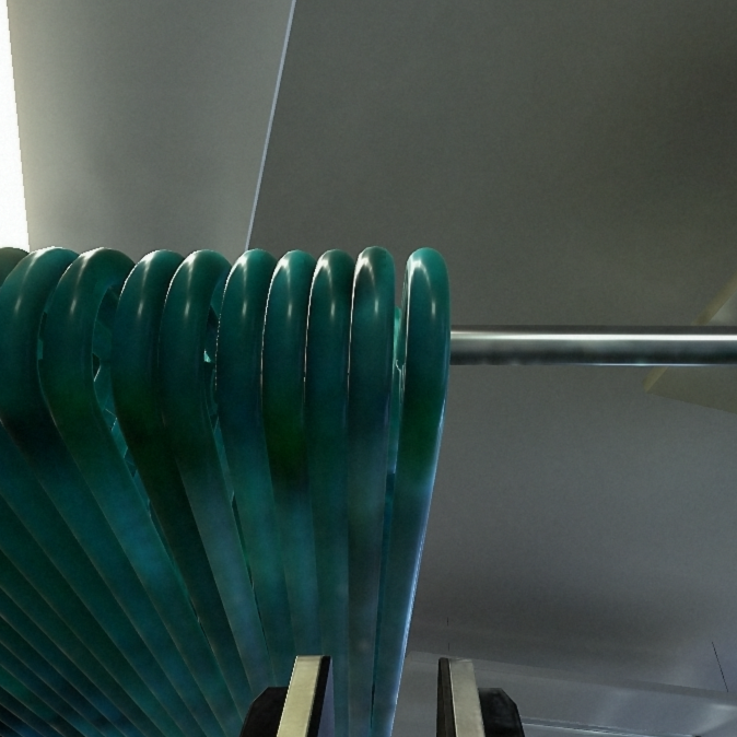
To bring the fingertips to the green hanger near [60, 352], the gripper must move 6 cm left, 7 cm up and 1 cm forward.
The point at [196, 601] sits 8 cm from the gripper's fingertips.
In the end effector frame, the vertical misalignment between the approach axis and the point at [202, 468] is 4 cm up.
